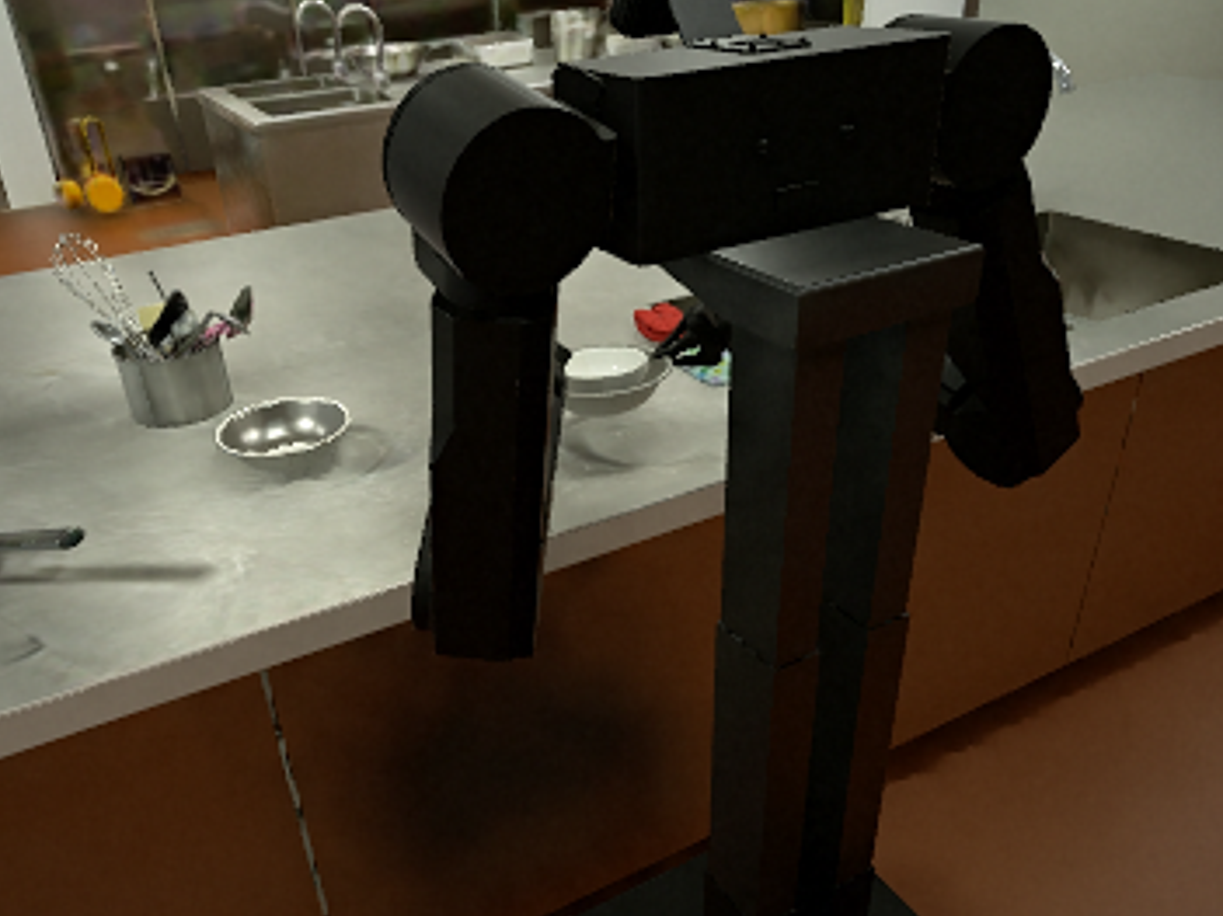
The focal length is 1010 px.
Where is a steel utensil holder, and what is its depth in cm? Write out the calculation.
Location: (172, 384)
Opposite edges: (122, 388), (229, 380)
Span in the image = sqrt((229 - 122)^2 + (388 - 380)^2) = 107 px
True span ≈ 14.8 cm
Distance from the camera = focal length * true span / span in the image = 1010 * 14.8 / 107 = 139.7 cm
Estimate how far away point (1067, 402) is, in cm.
99.1
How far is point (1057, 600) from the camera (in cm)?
182.2
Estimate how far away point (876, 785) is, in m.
0.920
